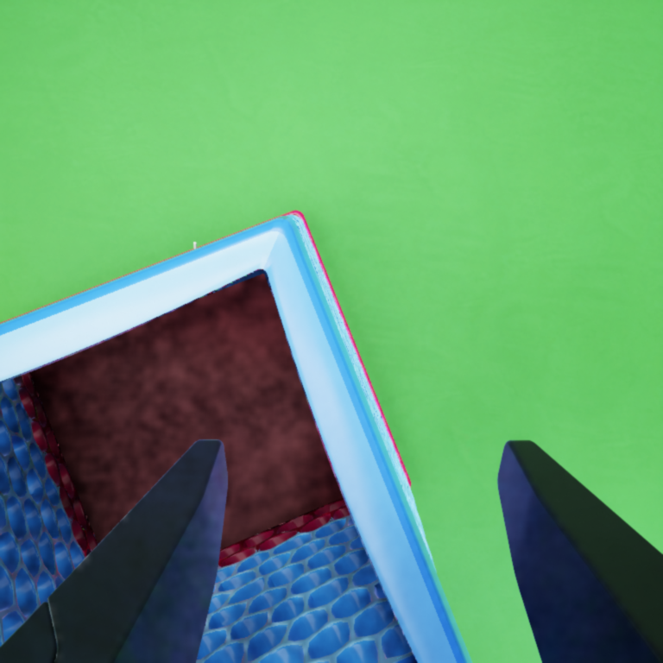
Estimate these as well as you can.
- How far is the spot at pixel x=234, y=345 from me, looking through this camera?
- 9.2 in
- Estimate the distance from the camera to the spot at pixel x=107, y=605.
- 2.3 in
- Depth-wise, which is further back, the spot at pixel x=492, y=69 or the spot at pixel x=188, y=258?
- The spot at pixel x=492, y=69
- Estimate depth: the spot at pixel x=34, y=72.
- 9.3 in
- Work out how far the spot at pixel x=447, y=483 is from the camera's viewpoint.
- 9.5 in
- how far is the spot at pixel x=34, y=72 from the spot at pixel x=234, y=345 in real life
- 5.6 in
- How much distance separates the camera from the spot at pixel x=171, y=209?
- 9.3 in
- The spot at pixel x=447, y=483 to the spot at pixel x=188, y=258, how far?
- 7.3 in
